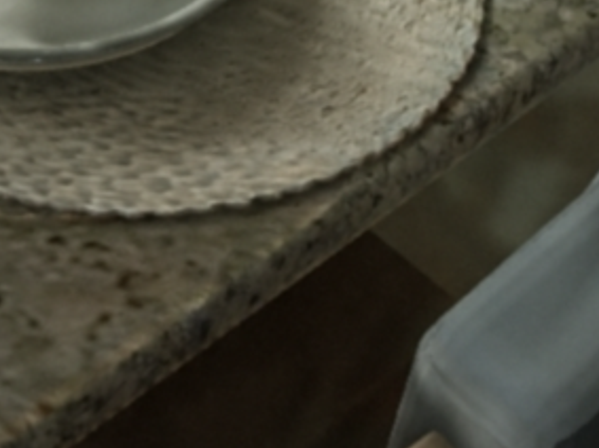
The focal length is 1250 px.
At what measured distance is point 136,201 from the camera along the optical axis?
2.111 ft

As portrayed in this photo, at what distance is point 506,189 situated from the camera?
3.532 ft

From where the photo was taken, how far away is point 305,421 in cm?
92.2

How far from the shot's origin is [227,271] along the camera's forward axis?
24.70 inches

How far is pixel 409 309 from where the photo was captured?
98.3 cm

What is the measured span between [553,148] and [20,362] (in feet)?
1.77

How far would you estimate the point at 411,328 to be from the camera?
0.97 meters

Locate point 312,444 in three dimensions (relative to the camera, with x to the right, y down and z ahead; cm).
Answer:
(1.0, 15.8, 91.1)

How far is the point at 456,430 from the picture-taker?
0.46 meters

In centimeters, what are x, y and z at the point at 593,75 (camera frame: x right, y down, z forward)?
(21.9, -11.1, 91.4)

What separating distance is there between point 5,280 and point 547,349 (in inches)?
11.34

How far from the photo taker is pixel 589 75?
3.009ft

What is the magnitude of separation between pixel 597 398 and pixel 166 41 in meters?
0.37

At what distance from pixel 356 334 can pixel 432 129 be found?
0.31 meters

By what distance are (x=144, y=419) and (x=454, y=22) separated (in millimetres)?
373

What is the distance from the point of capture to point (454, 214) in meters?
1.16

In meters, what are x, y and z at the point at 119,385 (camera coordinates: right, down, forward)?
(-0.082, 0.074, 0.595)
